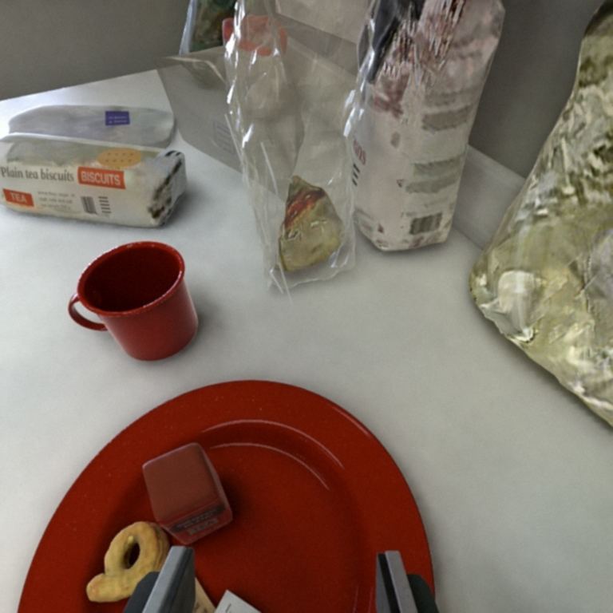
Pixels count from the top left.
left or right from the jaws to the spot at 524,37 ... right
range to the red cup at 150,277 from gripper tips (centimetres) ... 32.6
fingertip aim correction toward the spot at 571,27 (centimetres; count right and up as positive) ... [21.9, 29.1]
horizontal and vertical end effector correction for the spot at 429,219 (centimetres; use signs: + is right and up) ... [14.1, 14.9]
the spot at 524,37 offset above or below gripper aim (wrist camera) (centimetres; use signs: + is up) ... 30.2
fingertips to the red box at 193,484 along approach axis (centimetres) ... 9.6
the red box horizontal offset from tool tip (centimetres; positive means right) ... -6.1
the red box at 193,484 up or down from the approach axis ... down
